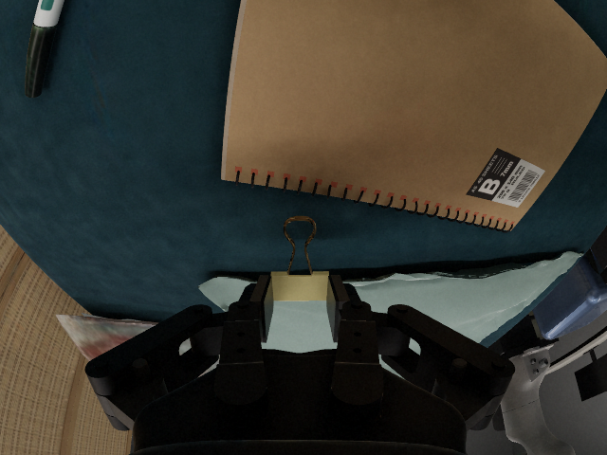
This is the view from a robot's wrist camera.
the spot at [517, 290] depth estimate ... 9.8 in
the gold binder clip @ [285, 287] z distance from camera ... 6.1 in
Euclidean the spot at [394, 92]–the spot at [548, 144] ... 4.4 in
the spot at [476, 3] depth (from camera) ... 2.9 in
